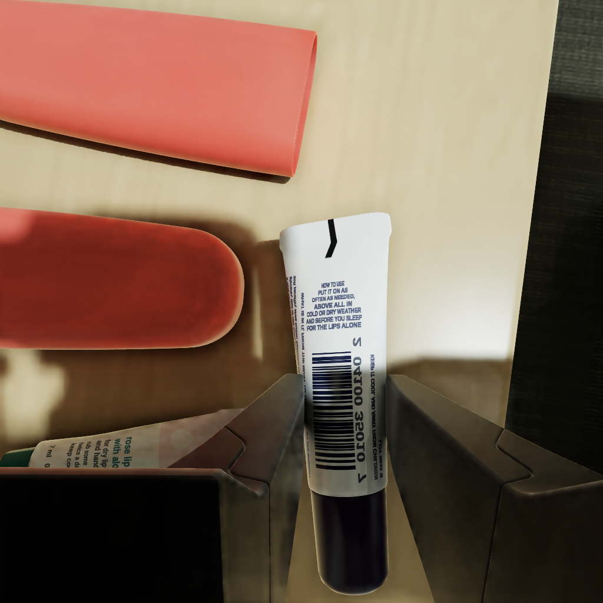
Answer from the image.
Measured point to point, point (x=444, y=439) and the white tube at (x=335, y=368) are 3.4 cm apart.
The white tube at (x=335, y=368) appears at a camera distance of 10.4 cm.
The depth of point (x=35, y=434) is 14.8 cm.
Measured from the camera, point (x=338, y=537) sits behind point (x=444, y=439) by 2.6 cm.
Point (x=417, y=409) appears at a camera distance of 8.5 cm.
Looking through the camera, point (x=403, y=286) is about 14.7 cm away.
From the viewpoint of this photo, point (x=175, y=294) is 12.8 cm away.
Point (x=72, y=277) lies at roughly 13.0 cm from the camera.
